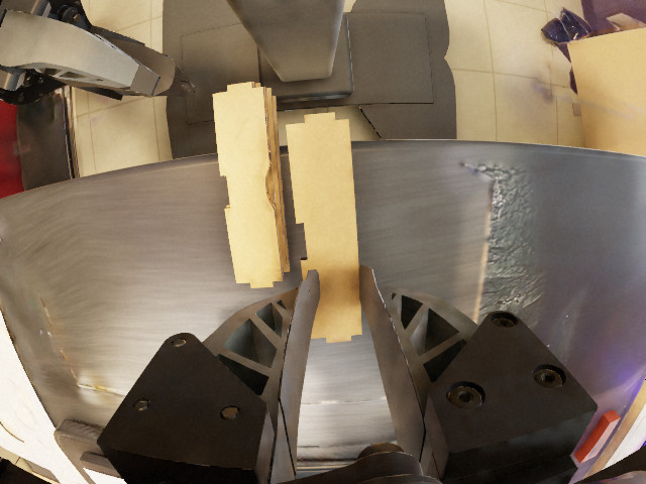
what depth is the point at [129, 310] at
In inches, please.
Roughly 7.0 inches.
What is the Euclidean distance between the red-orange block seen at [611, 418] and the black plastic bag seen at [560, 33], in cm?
About 105.3 centimetres.
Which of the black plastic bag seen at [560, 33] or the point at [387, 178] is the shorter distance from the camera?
Should be the point at [387, 178].
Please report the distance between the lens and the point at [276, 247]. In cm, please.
The depth is 14.2 centimetres.
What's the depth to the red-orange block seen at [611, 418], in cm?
Depth: 21.6 centimetres.
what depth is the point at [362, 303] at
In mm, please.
121 millimetres, roughly.
